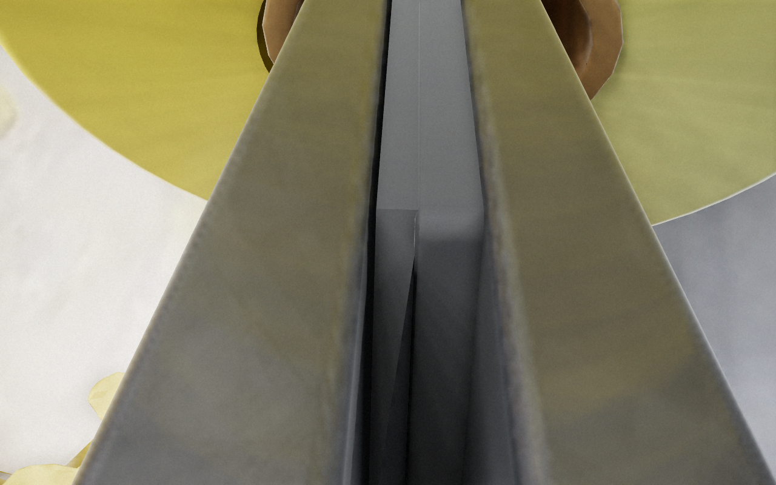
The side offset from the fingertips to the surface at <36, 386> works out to 8.8 cm to the left.
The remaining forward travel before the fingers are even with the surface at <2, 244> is 10.4 cm.
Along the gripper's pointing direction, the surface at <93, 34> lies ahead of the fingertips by 1.2 cm.
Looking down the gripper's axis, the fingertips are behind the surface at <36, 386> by 7.8 cm.
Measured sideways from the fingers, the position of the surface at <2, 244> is 10.2 cm to the left.
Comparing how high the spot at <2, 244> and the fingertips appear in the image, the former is lower.
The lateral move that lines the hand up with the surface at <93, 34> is 3.6 cm to the left.
